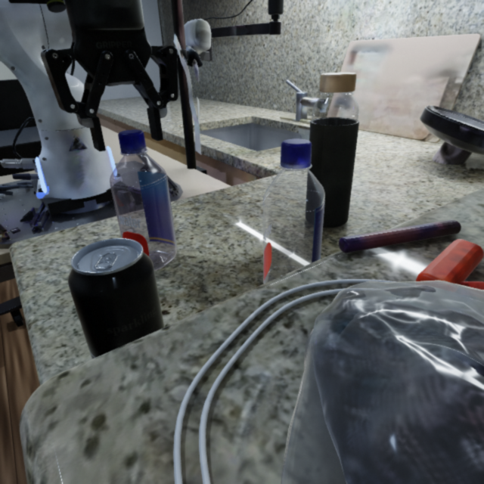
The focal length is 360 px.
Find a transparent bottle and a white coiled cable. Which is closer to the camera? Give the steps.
Transparent bottle: at (150, 192), depth ≈ 43.3 cm
White coiled cable: at (176, 448), depth ≈ 14.4 cm
Depths: 14.4 < 43.3
Closer: white coiled cable
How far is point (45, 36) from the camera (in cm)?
64.4
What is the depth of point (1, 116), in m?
1.258
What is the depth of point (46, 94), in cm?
67.6
